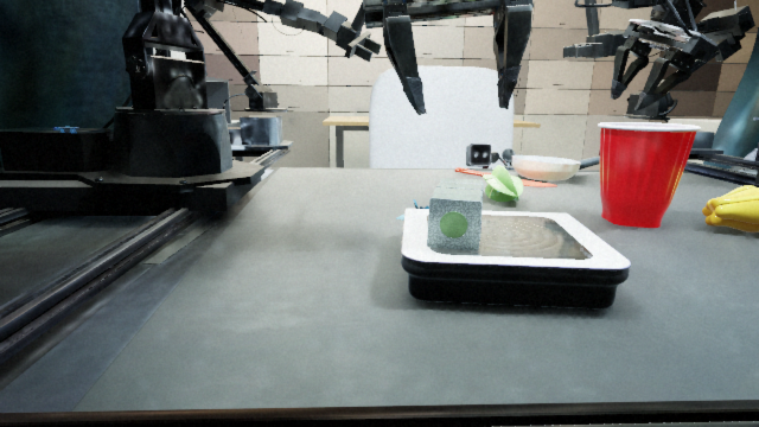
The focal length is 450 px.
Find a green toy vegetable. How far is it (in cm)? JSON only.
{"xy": [503, 187], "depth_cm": 60.3}
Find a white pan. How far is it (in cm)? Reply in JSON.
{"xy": [536, 170], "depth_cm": 76.2}
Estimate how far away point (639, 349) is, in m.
0.26
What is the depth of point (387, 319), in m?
0.29
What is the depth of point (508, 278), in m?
0.30
